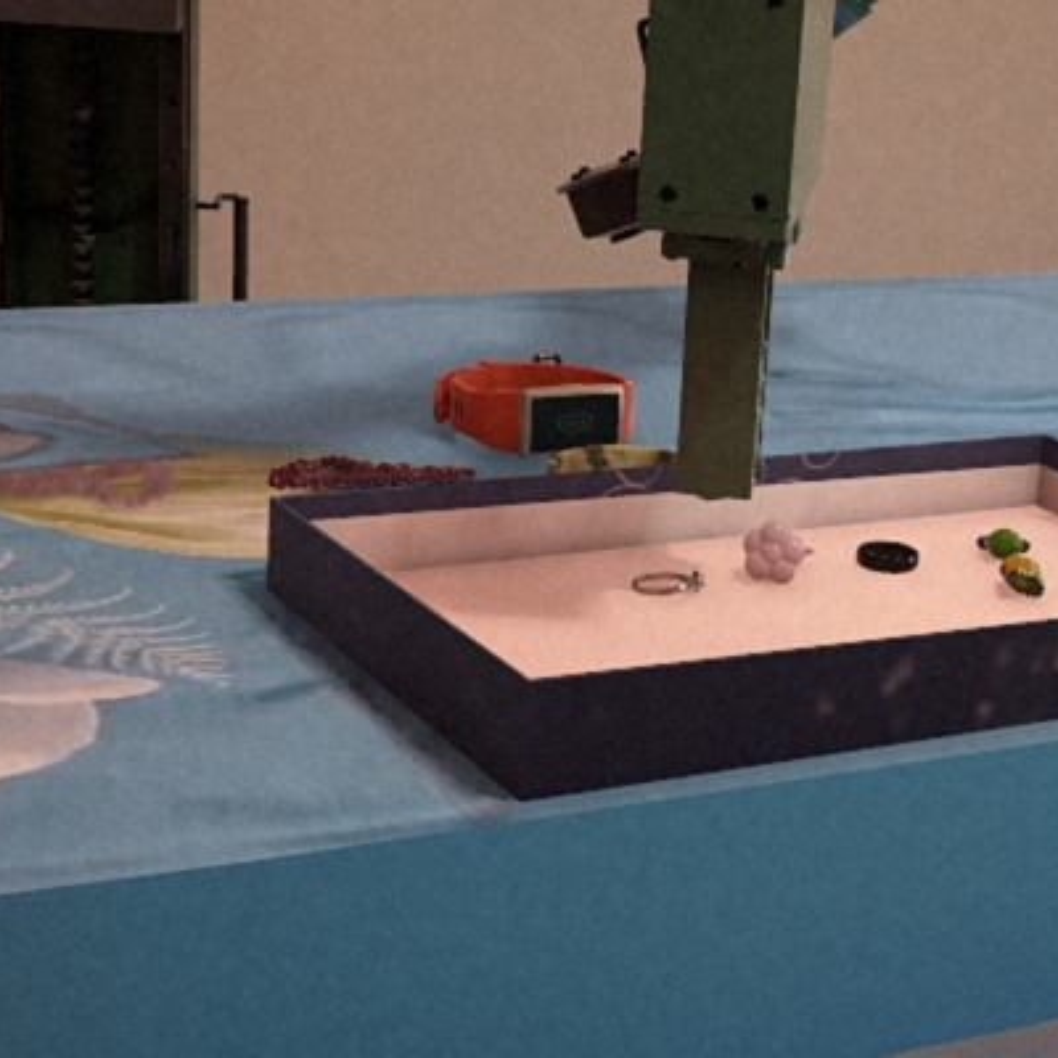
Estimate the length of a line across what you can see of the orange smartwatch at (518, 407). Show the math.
True size ≈ 7.9 cm
Edge pixels: (434, 417), (632, 395)
Apparent size = √((632 - 434)² + (417 - 395)²) = 199 px
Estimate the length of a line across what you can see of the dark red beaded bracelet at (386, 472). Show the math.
True size ≈ 7.5 cm
Edge pixels: (269, 472), (475, 472)
Apparent size = 475 - 269 = 206 px
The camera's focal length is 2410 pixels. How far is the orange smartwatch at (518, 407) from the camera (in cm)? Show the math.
Depth = focal length × true size / apparent size = 2410 × 7.9 / 199 = 95.7 cm
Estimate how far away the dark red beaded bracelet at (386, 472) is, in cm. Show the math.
Depth = focal length × true size / apparent size = 2410 × 7.5 / 206 = 87.7 cm
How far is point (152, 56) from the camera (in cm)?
158.2
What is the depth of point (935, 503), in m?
0.889
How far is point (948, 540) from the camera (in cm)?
86.1
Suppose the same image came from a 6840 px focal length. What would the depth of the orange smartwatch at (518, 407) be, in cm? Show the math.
Depth = focal length × true size / apparent size = 6840 × 7.9 / 199 = 271.5 cm
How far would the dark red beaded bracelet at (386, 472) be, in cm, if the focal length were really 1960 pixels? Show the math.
Depth = focal length × true size / apparent size = 1960 × 7.5 / 206 = 71.4 cm
